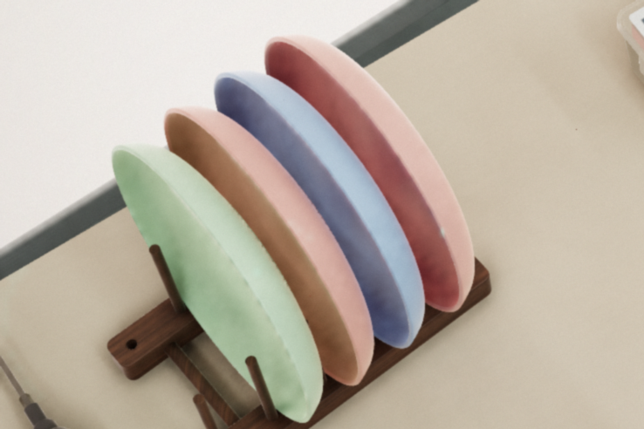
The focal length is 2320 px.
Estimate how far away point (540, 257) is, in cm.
141.6
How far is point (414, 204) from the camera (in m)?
1.35
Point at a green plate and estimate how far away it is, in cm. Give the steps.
Position in the image: (175, 205)
Endpoints: (135, 142), (314, 410)
Size in pixels = √((314 - 135)² + (410 - 142)²) = 322 px
True size ≈ 17.4 cm
Depth = focal length × true size / size in pixels = 2320 × 17.4 / 322 = 125.4 cm
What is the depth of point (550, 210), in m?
1.43
